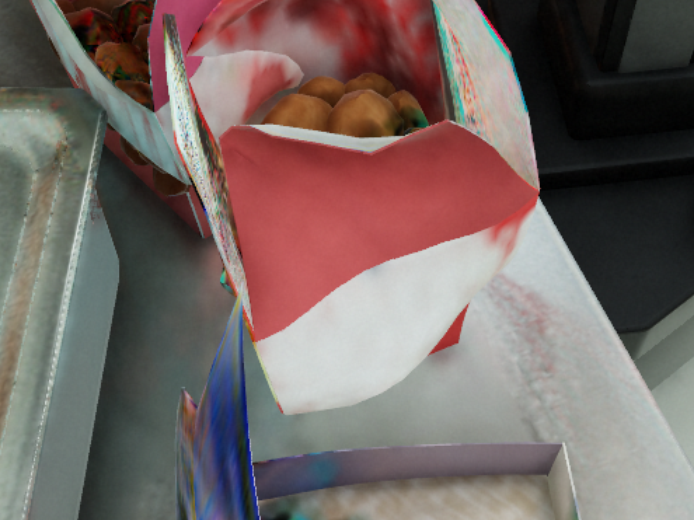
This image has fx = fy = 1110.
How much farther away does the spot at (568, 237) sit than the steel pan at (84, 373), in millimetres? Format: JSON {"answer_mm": 677}
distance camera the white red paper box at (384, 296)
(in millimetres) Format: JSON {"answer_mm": 336}
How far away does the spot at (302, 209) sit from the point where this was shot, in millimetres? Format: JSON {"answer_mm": 319}
